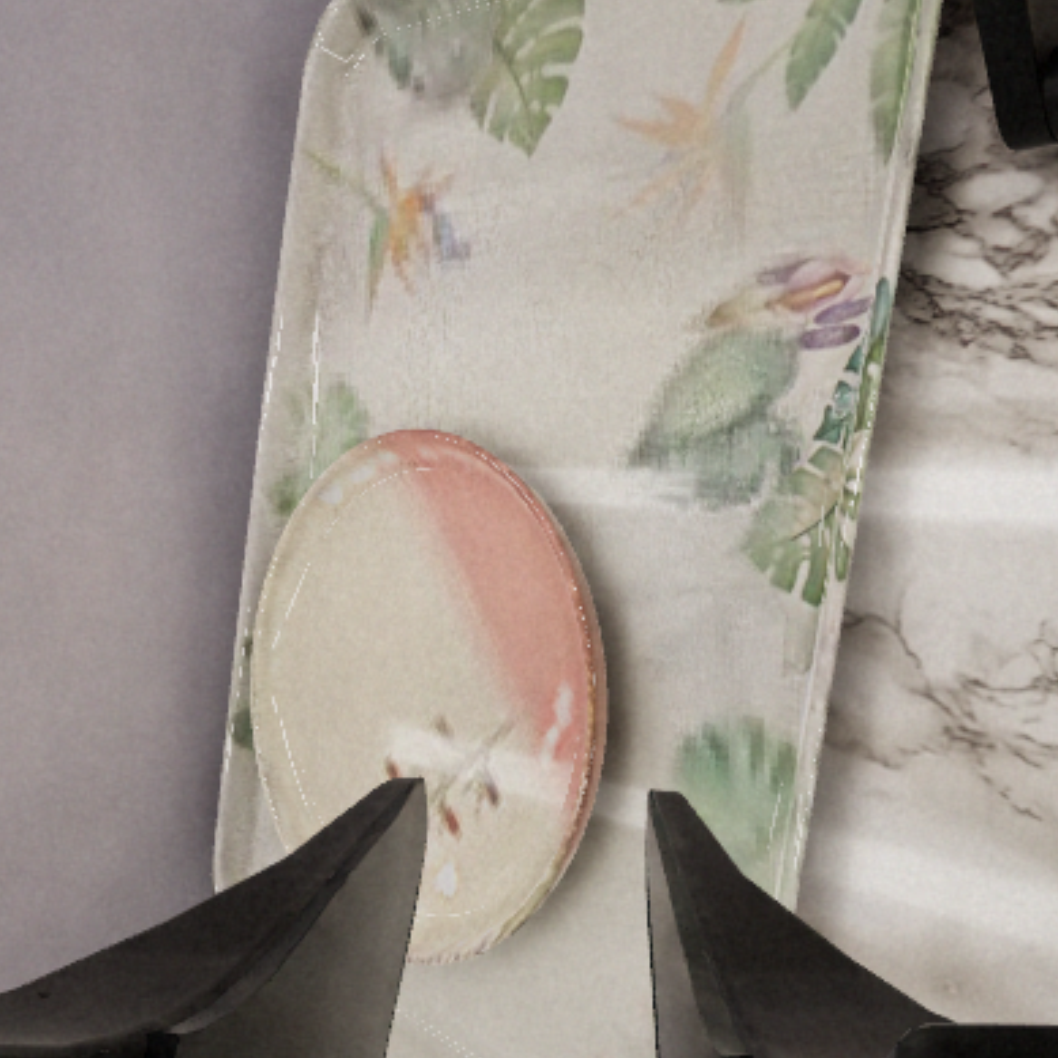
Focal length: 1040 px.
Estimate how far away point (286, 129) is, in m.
0.509
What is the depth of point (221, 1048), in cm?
7.1
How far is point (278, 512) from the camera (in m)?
0.487
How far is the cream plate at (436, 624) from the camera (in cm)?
40.5
